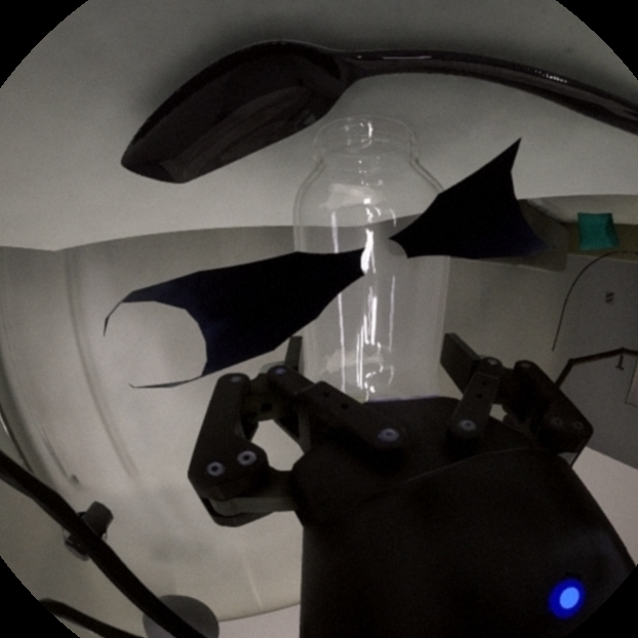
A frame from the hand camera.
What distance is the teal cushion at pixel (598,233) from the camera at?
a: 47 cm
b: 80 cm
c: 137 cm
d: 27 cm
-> b: 80 cm
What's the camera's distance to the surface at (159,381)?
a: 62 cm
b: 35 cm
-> a: 62 cm
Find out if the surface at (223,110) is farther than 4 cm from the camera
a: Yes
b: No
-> a: Yes
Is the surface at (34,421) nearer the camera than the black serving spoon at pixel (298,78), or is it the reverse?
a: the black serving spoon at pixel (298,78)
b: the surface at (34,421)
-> a: the black serving spoon at pixel (298,78)
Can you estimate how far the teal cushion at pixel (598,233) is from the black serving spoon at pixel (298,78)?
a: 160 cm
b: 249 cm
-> a: 160 cm
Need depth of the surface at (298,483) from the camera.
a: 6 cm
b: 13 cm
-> a: 6 cm
